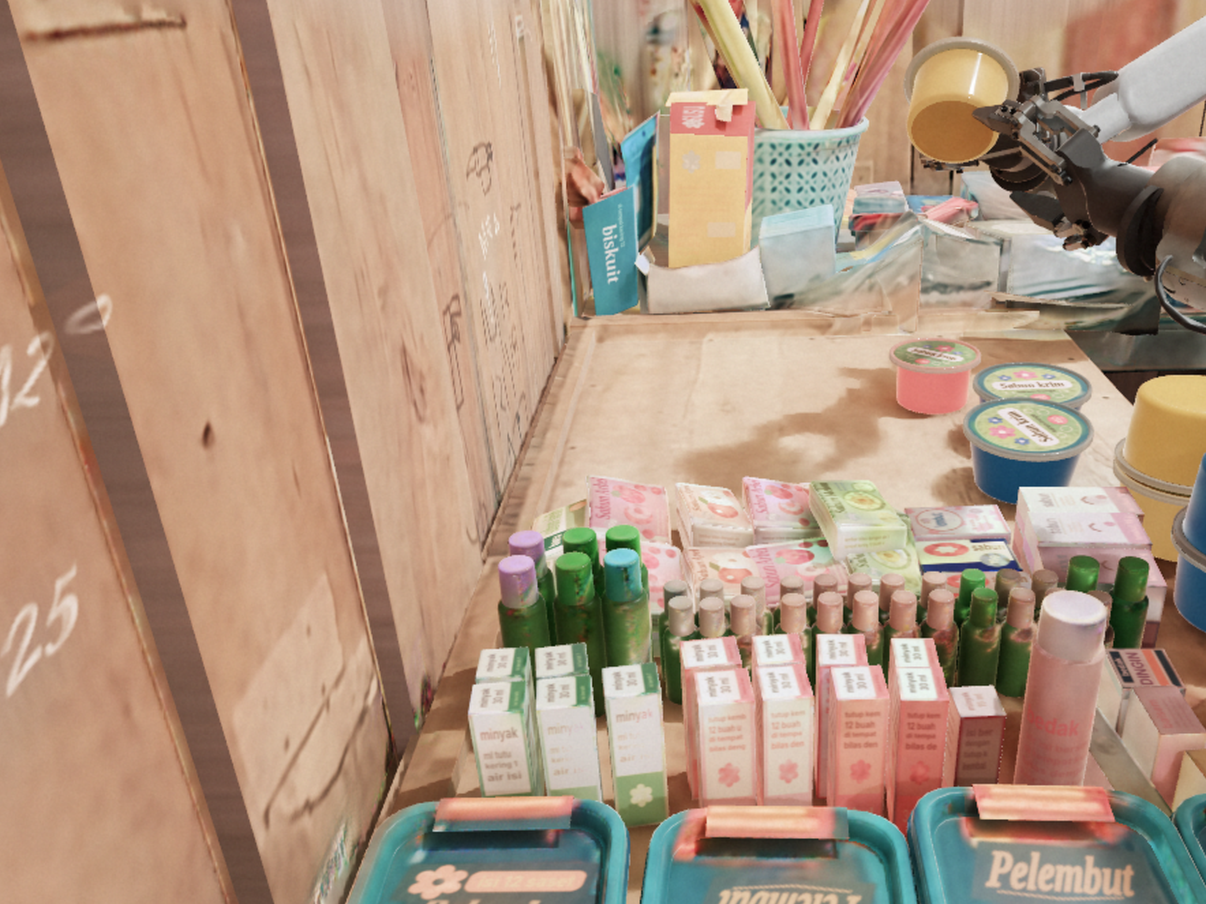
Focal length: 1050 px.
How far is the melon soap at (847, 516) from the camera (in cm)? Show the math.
Actual span ≈ 5.9 cm
Endpoints: (817, 522), (893, 508)
Span in the image = √((893 - 817)² + (522 - 508)²) = 77 px
Distance = focal length · actual span / span in the image = 1050 · 5.9 / 77 = 80.5 cm
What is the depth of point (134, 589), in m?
0.441
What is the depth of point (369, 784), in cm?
65.7
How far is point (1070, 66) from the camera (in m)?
1.921
